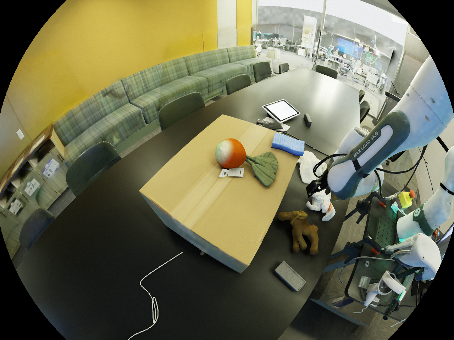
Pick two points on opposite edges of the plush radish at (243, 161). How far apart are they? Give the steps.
Real span ≈ 18.4 cm
Opposite edges: (215, 155), (277, 169)
Apparent span = √((277 − 215)² + (169 − 155)²) = 64 px
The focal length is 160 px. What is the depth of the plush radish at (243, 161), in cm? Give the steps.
Distance = focal length × real span / apparent span = 160 × 18.4 / 64 = 46.0 cm
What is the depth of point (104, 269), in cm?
45.8
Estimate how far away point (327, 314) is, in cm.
74.0
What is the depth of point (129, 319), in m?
0.336
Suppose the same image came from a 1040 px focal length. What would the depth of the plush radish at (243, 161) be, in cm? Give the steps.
Distance = focal length × real span / apparent span = 1040 × 18.4 / 64 = 299.0 cm
